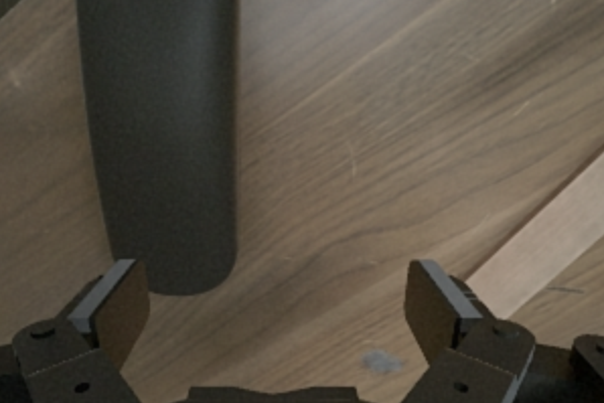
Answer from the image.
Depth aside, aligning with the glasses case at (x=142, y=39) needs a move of 50mm left and 77mm up.
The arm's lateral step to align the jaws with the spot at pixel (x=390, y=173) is 57mm right.
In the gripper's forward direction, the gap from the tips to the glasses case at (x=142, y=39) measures 42mm.
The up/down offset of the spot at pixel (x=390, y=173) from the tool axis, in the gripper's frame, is 18mm up.
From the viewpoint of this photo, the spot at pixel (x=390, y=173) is 213mm away.
